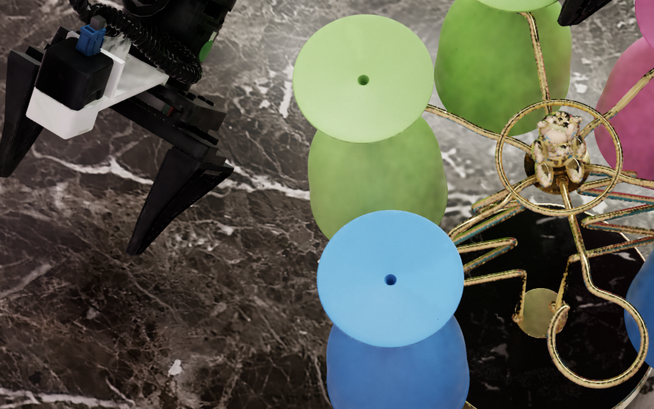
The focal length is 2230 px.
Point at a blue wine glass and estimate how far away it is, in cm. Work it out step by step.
Location: (395, 300)
Opposite edges: (327, 314), (457, 307)
Size in pixels = sqrt((457 - 327)**2 + (314 - 307)**2) = 130 px
Real size ~ 6.6 cm
Depth = focal length * real size / size in pixels = 2230 * 6.6 / 130 = 113.2 cm
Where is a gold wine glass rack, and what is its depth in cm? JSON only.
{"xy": [543, 286], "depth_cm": 143.8}
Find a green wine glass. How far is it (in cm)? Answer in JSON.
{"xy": [335, 87], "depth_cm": 118.5}
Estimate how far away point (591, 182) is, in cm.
122.6
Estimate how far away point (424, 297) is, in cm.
113.7
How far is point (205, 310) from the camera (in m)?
1.463
